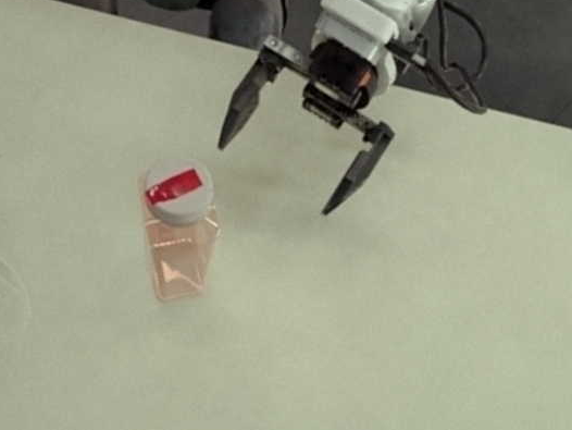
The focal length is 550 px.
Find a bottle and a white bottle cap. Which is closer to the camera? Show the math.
Bottle: pixel (191, 258), depth ≈ 35.7 cm
White bottle cap: pixel (164, 191), depth ≈ 31.0 cm
Compare the depths: 31.0 < 35.7
Closer: white bottle cap
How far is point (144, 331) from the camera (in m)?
0.443
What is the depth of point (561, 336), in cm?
52.4
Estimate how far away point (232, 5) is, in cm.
68.2
